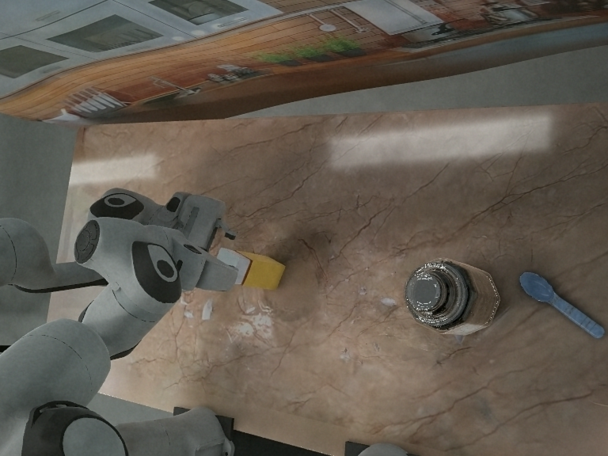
[request] Report the depth value at the glass jar at pixel (465, 318).
[reply] 96.3 centimeters
[request] which is nearer, the blue scoop at pixel (545, 292) or the yellow jar at pixel (261, 276)
[reply] the blue scoop
[request] Depth check: is the surface at (504, 336) in front of the surface at (222, 455) from the camera's point of view?
[reply] yes
[request] Farther one, the surface at (190, 445) or the surface at (55, 367)?
[reply] the surface at (190, 445)
[request] How big is the depth gap between the surface at (381, 222) and the surface at (75, 343)?
[reply] 46.9 centimeters
[request] I want to know how far the surface at (522, 260) is from the camera.
[reply] 104.4 centimeters
